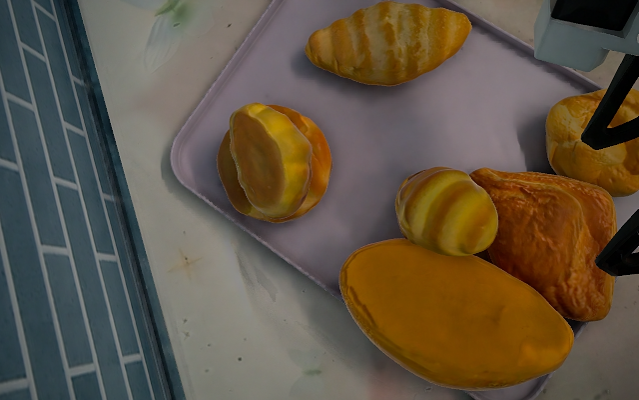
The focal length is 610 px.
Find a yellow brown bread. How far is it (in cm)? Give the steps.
Pixel: (285, 178)
Edges: (258, 103), (289, 216)
Apparent size = sqrt((289 - 258)^2 + (216 - 103)^2) = 117 px
Physical size ≈ 9.7 cm
Depth = focal length * physical size / apparent size = 610 * 9.7 / 117 = 50.6 cm
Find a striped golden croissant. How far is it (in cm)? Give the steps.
Pixel: (393, 49)
Edges: (318, 66), (467, 17)
Apparent size = sqrt((467 - 318)^2 + (66 - 17)^2) = 157 px
Physical size ≈ 13.3 cm
Depth = focal length * physical size / apparent size = 610 * 13.3 / 157 = 51.7 cm
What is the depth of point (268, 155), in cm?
48.3
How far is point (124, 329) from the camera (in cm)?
52.6
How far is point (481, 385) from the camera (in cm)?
44.1
